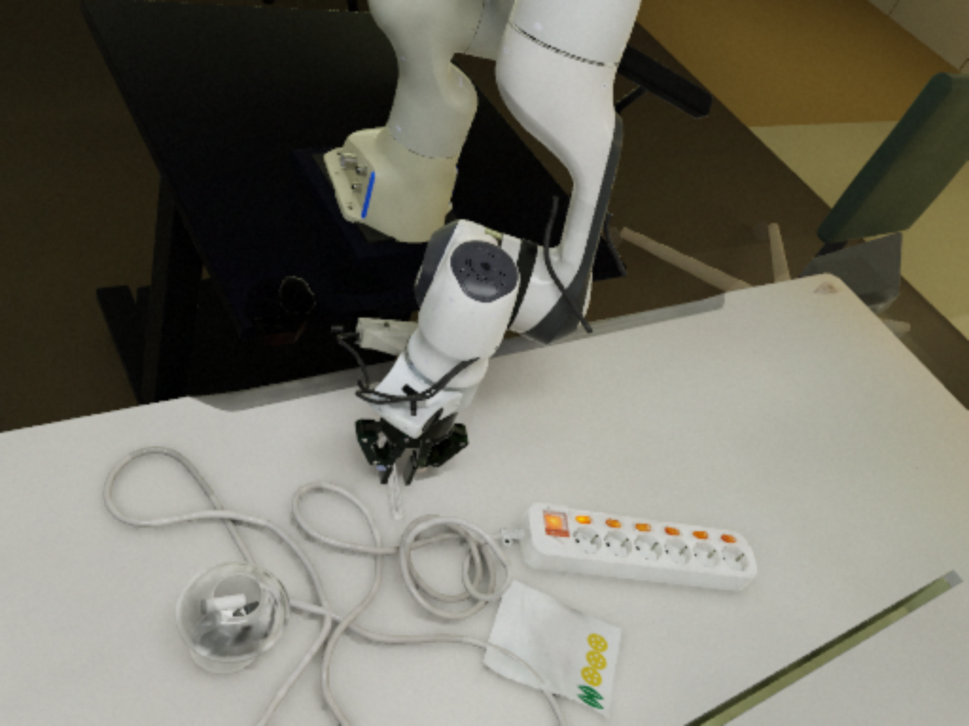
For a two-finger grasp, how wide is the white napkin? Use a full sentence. The real-world width of the white napkin is close to 0.150 m.
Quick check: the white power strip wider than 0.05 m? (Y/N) Y.
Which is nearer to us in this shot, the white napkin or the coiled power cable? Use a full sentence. From the camera's viewpoint, the closer of the white napkin and the coiled power cable is the coiled power cable.
